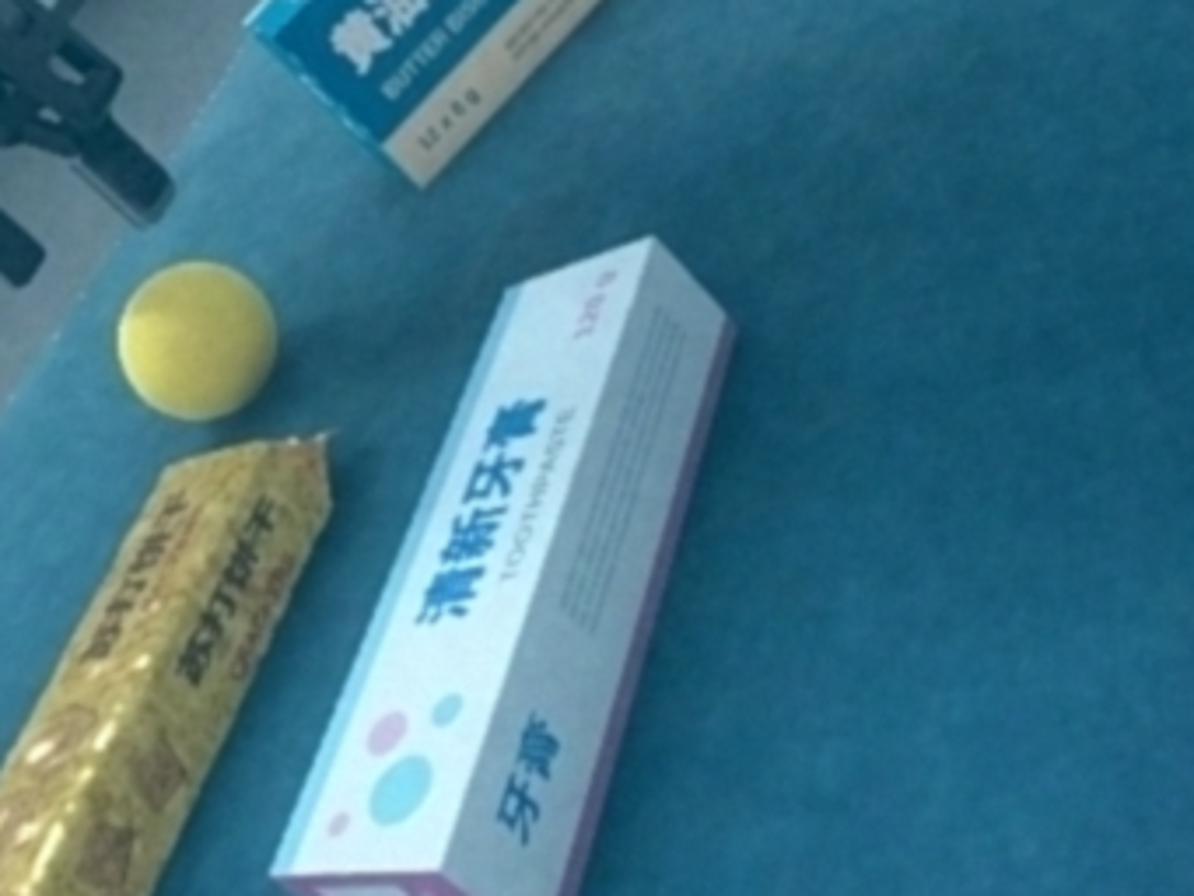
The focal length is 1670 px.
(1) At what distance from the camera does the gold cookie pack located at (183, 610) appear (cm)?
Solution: 50.7
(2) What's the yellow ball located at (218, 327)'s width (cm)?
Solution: 5.9
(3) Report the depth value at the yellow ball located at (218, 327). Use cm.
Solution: 63.3
